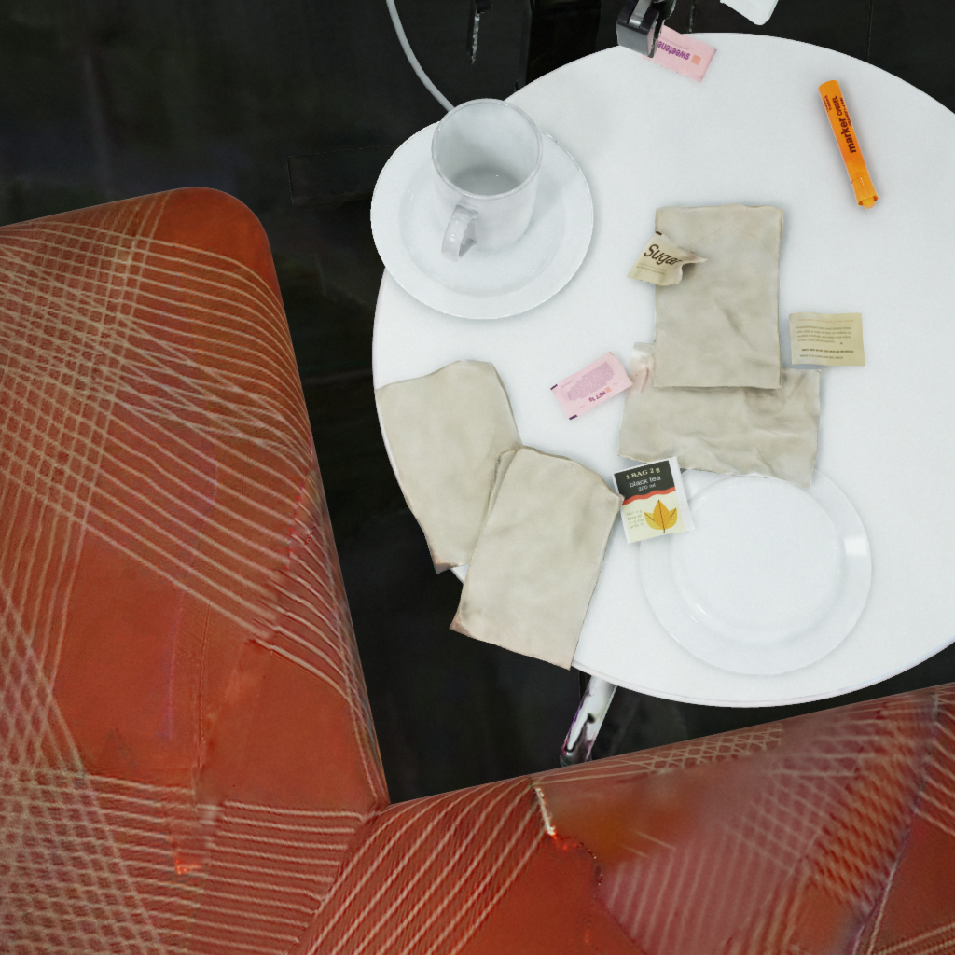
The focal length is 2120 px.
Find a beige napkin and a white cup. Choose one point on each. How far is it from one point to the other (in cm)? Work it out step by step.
Beige napkin: at (517, 574), depth ≈ 172.7 cm
White cup: at (497, 155), depth ≈ 180.7 cm
Offset in the image plane ≈ 35.4 cm
Depth offset = 180.7 - 172.7 = 8.0 cm
Distance = sqrt(offset in the image plane^2 + depth offset^2) = sqrt(35.4^2 + 8.0^2) = 36.3 cm
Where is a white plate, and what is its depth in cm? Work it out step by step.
Pixel: (735, 588)
Edges: (640, 573), (870, 571)
Span in the image = sqrt((870 - 640)^2 + (573 - 571)^2) = 230 px
Actual span ≈ 18.9 cm
Distance = focal length * actual span / span in the image = 2120 * 18.9 / 230 = 174.2 cm
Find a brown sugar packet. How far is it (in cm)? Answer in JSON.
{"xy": [662, 267], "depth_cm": 180.7}
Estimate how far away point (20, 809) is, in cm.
193.6
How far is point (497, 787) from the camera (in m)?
1.966
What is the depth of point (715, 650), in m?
1.714
